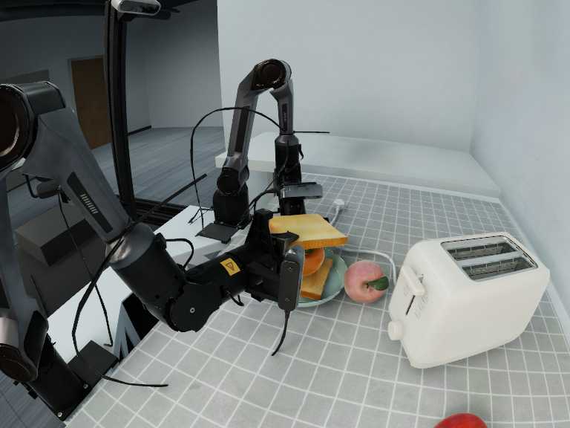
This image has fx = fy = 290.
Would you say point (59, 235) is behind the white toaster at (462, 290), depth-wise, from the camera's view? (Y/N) Y.
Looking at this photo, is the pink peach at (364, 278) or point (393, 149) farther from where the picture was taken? Point (393, 149).
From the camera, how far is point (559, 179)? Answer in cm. About 49.8 cm.
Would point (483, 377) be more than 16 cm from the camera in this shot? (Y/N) Y.
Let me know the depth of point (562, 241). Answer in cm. About 46.2 cm.
